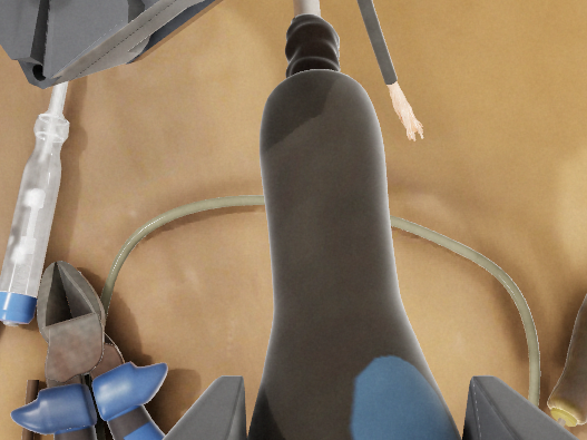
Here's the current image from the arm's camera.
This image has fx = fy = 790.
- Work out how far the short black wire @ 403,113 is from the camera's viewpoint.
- About 24.4 centimeters.
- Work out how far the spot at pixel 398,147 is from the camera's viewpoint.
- About 30.5 centimeters.
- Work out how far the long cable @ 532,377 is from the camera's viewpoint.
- About 28.2 centimeters.
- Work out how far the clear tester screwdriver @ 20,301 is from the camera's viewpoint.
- About 26.3 centimeters.
